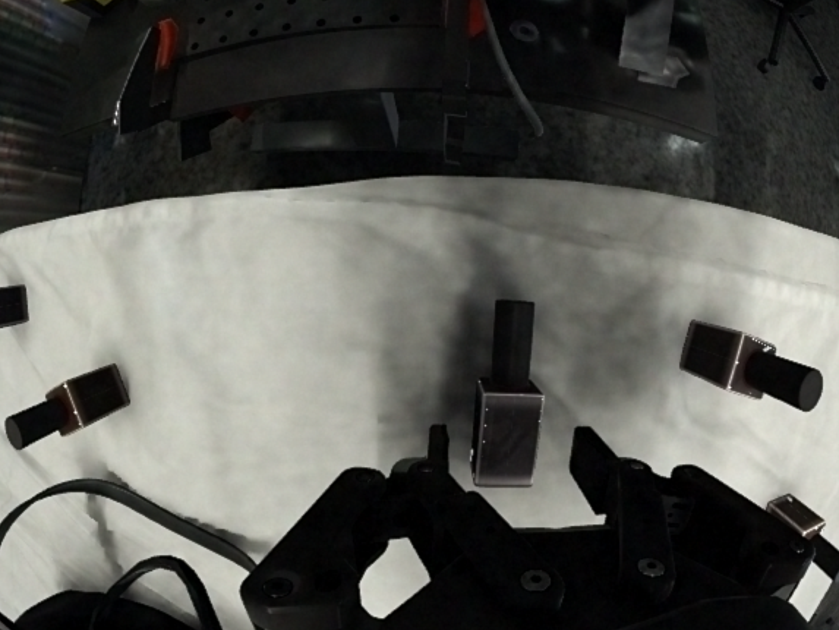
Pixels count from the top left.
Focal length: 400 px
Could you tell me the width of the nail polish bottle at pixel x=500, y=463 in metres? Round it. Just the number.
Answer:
0.03
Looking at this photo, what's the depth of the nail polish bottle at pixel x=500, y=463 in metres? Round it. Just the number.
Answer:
0.17
